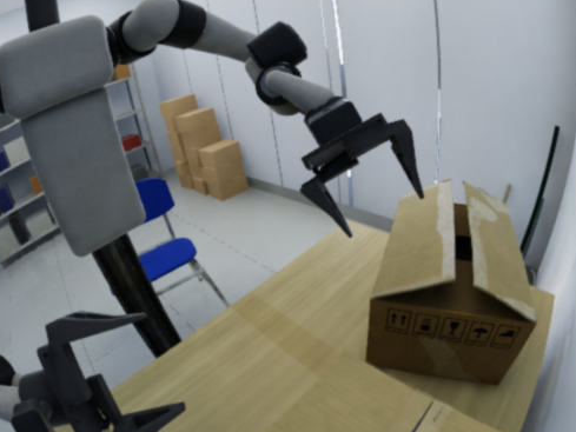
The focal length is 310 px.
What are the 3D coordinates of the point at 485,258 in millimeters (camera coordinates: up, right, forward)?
(-54, 268, 357)

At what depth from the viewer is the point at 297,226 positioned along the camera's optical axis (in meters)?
2.274

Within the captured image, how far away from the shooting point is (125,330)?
153.8cm

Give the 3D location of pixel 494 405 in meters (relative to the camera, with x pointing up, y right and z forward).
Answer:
(-0.291, 0.323, 0.341)

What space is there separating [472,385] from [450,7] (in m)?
1.556

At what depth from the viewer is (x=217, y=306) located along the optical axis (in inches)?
64.78

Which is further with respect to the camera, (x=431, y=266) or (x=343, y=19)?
(x=343, y=19)

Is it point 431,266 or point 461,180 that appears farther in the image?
point 461,180

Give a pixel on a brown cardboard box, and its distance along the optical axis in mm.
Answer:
[483, 297], 354 mm

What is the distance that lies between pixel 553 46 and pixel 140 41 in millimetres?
1529

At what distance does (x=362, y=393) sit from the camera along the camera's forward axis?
0.900 feet

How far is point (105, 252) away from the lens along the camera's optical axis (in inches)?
24.88

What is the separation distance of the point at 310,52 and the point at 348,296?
174.0 centimetres

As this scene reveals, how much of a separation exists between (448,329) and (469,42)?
142.0 cm

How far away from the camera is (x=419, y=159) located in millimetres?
1651

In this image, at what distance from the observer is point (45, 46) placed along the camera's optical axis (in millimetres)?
318

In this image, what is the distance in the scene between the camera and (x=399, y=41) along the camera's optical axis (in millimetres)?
1399

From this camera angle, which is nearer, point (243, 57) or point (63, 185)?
point (63, 185)

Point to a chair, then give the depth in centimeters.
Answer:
(172, 250), 143.4 centimeters
